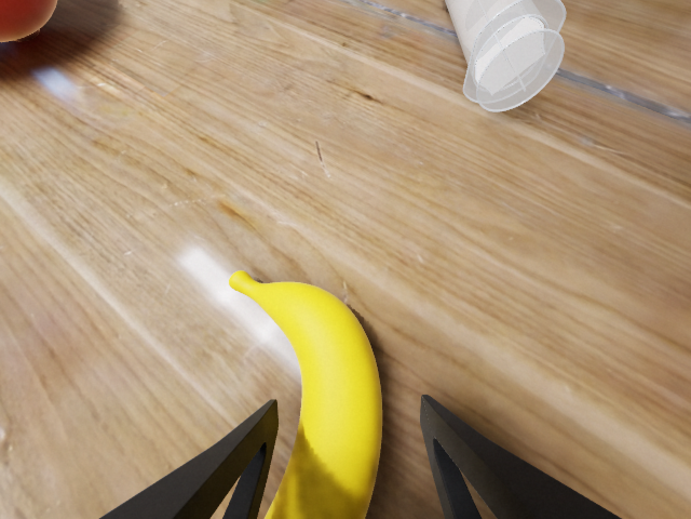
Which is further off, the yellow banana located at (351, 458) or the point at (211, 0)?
The point at (211, 0), I'd say.
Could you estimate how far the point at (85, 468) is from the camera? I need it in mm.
It's 114mm away.
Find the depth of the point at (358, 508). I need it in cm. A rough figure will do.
Depth: 8cm.
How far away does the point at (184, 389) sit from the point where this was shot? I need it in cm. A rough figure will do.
Depth: 13cm.
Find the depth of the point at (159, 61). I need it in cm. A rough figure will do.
It's 22cm away.
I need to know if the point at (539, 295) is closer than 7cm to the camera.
no
